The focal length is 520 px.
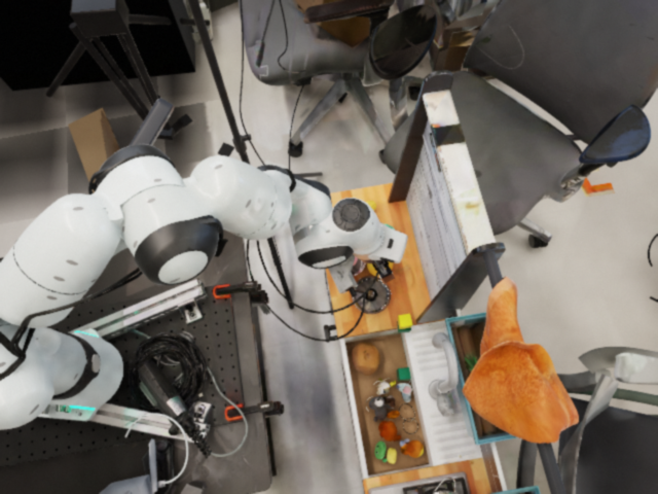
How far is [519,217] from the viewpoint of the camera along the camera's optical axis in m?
1.498

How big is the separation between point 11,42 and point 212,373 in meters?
1.696

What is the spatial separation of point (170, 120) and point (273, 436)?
134.7cm

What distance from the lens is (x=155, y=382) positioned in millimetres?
1060

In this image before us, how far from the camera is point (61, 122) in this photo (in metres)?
2.203

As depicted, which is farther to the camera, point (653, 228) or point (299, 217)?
point (653, 228)

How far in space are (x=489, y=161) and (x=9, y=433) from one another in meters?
1.409

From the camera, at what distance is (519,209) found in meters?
1.505

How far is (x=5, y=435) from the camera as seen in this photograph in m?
1.086

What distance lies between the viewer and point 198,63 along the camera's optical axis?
230.0cm

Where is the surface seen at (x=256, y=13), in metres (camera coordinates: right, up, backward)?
(-0.242, 0.779, -1.734)

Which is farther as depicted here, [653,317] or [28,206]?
[28,206]

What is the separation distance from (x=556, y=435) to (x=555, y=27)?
1136 mm

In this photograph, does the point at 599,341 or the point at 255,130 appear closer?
the point at 599,341

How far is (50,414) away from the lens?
3.436 feet

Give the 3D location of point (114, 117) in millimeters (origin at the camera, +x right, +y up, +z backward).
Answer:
(-912, 549, -2207)

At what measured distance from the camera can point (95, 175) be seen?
710 mm

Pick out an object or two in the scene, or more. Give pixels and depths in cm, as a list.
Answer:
- grey faucet spout [448, 385]: 107.3 cm
- dark grey cylinder [157, 396]: 104.4 cm
- orange towel [502, 382]: 78.2 cm
